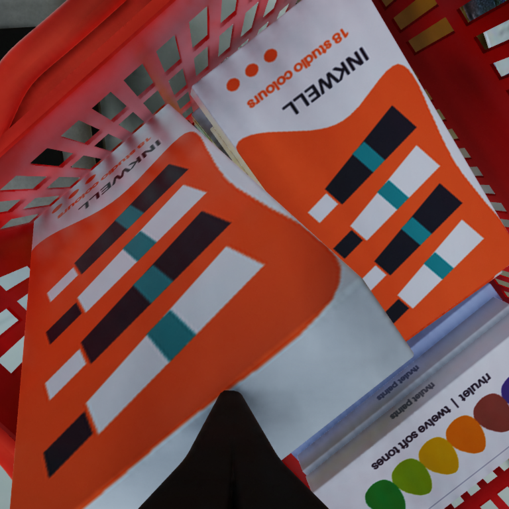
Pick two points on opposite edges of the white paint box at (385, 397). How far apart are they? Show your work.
Actual span ≈ 21.1 cm
Endpoints: (300, 464), (506, 302)
Span in pixels = √((506 − 300)² + (464 − 302)²) = 262 px
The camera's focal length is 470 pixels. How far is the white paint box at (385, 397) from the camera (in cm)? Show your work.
Distance from the camera = focal length × actual span ÷ span in pixels = 470 × 21.1 ÷ 262 = 37.9 cm
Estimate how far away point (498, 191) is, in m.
0.322
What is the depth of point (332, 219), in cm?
28.9
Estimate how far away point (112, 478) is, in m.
0.111
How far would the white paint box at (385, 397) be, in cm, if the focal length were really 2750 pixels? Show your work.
Distance from the camera = focal length × actual span ÷ span in pixels = 2750 × 21.1 ÷ 262 = 221.5 cm
